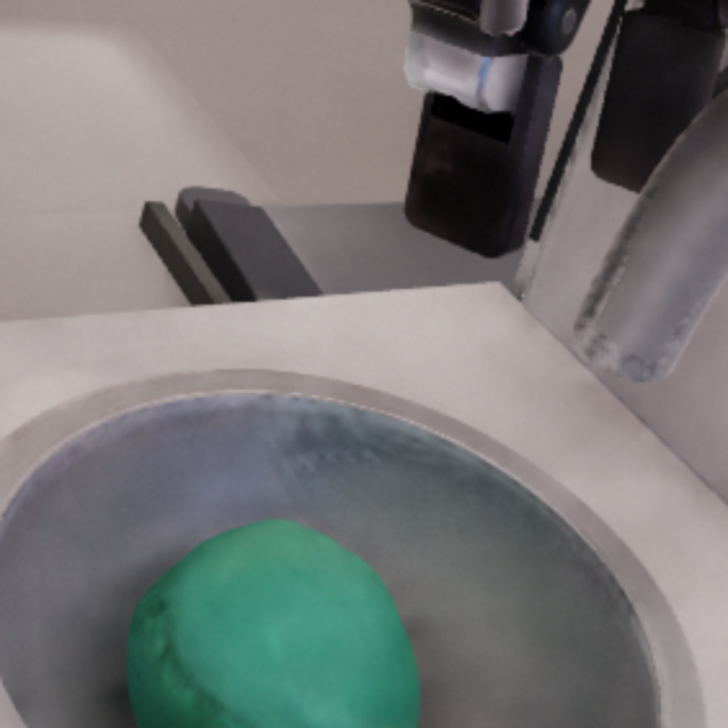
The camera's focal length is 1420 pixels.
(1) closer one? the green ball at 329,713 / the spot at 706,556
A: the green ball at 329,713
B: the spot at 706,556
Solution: A: the green ball at 329,713
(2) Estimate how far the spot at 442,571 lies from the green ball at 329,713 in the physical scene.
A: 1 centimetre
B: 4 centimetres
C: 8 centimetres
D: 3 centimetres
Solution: C: 8 centimetres
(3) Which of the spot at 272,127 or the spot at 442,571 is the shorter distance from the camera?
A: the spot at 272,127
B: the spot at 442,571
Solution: B: the spot at 442,571
